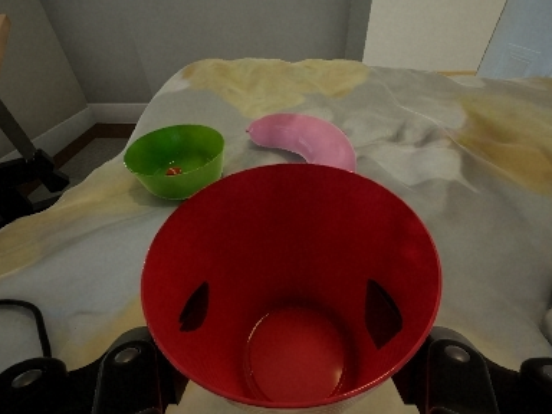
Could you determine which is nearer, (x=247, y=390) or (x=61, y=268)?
(x=247, y=390)

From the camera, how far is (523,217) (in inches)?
11.13

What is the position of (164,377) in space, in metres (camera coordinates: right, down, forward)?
(-0.030, 0.047, 0.073)

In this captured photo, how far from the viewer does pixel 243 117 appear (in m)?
0.467

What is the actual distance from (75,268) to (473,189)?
0.436 meters

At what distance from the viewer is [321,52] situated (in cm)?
159.6

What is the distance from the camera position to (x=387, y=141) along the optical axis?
1.366 ft

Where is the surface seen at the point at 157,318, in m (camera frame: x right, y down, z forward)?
(-0.029, 0.028, 0.067)

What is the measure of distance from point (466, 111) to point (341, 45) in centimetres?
129.4

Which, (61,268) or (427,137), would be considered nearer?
(61,268)

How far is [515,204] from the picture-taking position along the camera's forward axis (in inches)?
11.66

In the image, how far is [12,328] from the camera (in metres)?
0.214

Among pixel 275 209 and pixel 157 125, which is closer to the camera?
pixel 275 209

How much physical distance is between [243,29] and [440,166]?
1.624 m

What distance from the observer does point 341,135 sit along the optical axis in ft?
0.986

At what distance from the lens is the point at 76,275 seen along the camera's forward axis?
0.244 m

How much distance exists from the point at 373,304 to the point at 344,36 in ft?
5.913

